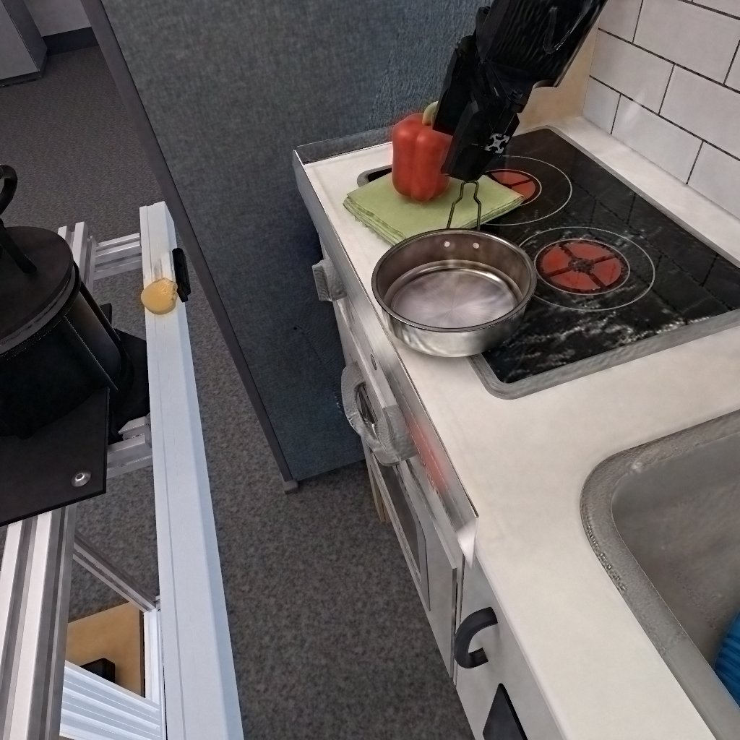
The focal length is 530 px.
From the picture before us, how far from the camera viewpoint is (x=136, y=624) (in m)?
0.818

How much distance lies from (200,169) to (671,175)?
48.7 centimetres

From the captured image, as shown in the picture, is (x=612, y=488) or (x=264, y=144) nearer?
(x=612, y=488)

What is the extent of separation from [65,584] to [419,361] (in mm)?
210

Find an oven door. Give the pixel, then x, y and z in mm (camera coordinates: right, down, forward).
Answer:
(412,507), at (36, 115, 443)

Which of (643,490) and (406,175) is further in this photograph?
(406,175)

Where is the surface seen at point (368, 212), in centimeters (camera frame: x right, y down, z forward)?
(-0.1, -12.6, 42.3)

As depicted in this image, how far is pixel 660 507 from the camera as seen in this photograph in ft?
0.982

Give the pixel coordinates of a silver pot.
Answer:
[480, 286]

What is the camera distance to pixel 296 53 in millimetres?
570

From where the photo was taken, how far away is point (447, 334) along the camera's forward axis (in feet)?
0.964

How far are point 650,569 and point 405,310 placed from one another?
204 mm

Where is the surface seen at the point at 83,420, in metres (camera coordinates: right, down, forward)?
(-0.146, 0.026, 0.269)

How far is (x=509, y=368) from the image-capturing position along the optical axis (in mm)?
303

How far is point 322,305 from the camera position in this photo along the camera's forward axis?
31.27 inches

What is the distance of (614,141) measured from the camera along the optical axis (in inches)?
18.52

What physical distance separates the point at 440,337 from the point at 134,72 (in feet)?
1.531

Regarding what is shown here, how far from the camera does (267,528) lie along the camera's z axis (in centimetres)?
99.7

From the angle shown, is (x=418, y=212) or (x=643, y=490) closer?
(x=643, y=490)
